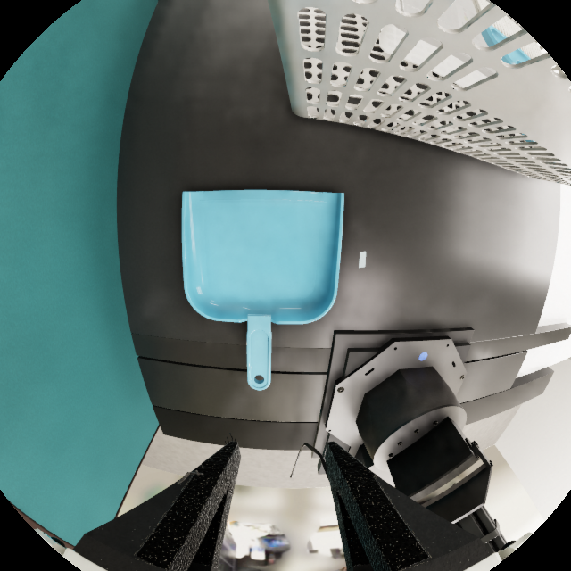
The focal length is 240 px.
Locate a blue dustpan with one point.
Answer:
(292, 236)

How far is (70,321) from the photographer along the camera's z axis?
258mm

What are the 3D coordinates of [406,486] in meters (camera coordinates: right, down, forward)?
(0.125, 0.209, 0.167)

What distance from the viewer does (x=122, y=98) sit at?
0.925 ft

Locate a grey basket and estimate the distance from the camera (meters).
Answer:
(287,23), 0.054 meters

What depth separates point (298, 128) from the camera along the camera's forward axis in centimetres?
20.2

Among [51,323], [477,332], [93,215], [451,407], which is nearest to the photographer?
[451,407]

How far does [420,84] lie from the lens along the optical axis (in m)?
0.18

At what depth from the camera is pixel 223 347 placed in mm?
270

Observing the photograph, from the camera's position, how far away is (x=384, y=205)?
224 mm

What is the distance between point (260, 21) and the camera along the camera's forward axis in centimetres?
15.7

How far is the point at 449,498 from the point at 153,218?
422mm

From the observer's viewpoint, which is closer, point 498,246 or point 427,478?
point 427,478

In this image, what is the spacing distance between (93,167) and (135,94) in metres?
0.17

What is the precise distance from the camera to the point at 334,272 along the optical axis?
0.22 metres

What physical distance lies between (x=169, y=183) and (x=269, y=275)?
0.473 feet

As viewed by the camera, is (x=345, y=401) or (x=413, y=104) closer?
(x=413, y=104)

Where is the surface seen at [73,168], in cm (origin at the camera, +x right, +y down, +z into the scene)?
(-31.2, -17.3, 22.8)

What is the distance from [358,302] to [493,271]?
209 mm
